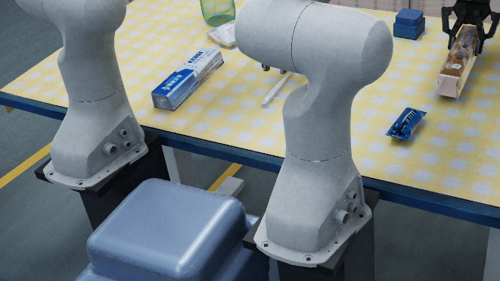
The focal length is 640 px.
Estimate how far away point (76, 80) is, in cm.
121.6
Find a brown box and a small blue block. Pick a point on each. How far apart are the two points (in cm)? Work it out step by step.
Brown box: at (461, 61), depth ~ 141.7 cm
Small blue block: at (412, 29), depth ~ 163.3 cm
Gap across the image ~ 12.7 cm
Depth gap = 163.3 - 141.7 = 21.6 cm
Straight-line distance = sqrt(gap across the image**2 + depth gap**2) = sqrt(12.7**2 + 21.6**2) = 25.1 cm
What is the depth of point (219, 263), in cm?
111.3
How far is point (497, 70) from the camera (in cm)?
149.8
